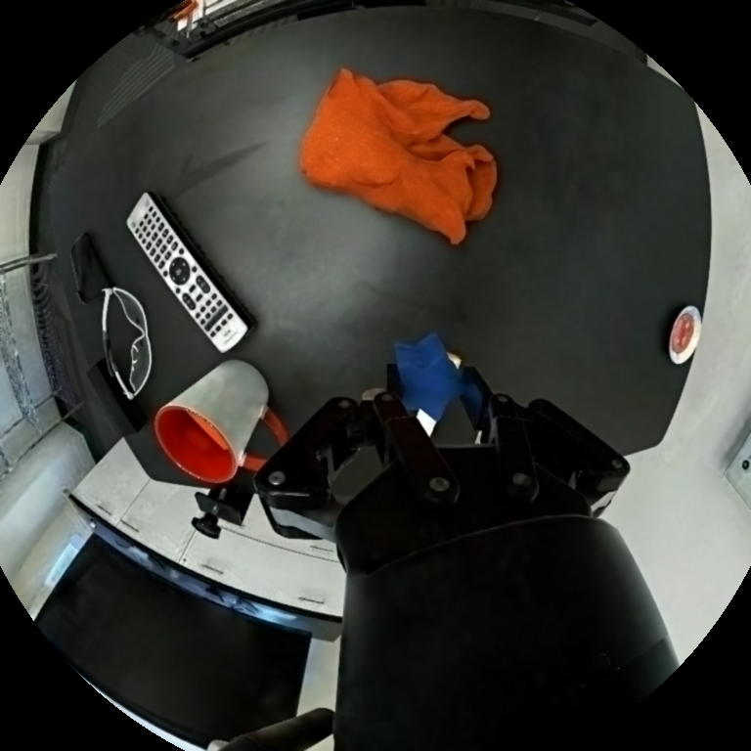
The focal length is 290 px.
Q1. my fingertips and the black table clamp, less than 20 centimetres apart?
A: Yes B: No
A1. B

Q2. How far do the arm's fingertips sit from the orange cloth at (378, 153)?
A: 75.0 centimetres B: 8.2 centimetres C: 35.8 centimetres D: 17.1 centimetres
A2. D

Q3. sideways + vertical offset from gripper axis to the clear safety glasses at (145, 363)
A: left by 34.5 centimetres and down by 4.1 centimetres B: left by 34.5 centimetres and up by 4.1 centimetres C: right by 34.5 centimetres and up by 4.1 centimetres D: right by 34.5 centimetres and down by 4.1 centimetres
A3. A

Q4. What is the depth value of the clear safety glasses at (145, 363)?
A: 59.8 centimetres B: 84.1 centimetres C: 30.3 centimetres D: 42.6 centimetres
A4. C

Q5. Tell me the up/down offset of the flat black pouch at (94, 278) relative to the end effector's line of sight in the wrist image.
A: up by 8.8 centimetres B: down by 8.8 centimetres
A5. A

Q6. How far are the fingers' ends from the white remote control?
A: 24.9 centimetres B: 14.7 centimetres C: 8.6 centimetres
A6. A

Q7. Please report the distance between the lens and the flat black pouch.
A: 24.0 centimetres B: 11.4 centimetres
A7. A

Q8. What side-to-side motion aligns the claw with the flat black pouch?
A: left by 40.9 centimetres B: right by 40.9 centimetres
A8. A

